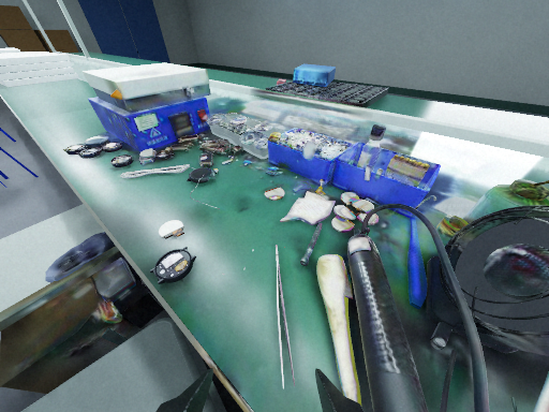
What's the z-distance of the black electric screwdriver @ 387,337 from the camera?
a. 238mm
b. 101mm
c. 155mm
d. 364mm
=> c. 155mm
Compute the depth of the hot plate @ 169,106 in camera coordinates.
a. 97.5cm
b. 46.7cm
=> b. 46.7cm
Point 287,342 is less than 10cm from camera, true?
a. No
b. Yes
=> a. No
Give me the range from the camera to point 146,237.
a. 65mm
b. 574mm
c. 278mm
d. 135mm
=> c. 278mm
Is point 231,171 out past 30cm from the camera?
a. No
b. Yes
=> b. Yes
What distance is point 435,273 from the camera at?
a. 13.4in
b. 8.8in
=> b. 8.8in
